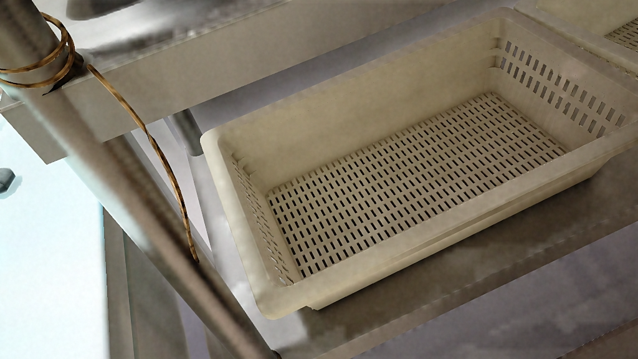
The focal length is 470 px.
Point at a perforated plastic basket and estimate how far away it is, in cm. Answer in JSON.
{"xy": [301, 148], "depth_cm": 74.6}
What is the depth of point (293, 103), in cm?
70.9
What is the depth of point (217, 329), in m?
0.455
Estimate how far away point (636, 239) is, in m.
1.028
